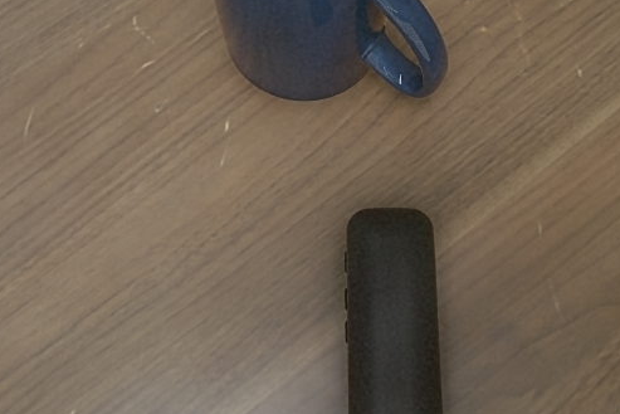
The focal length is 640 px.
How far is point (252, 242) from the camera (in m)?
0.308
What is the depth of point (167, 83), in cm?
32.7
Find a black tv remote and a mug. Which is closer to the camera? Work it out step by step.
Black tv remote: at (398, 349), depth ≈ 27.6 cm
Mug: at (307, 1), depth ≈ 24.4 cm
Comparison: 24.4 < 27.6
Closer to the camera: mug
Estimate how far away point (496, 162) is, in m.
0.325
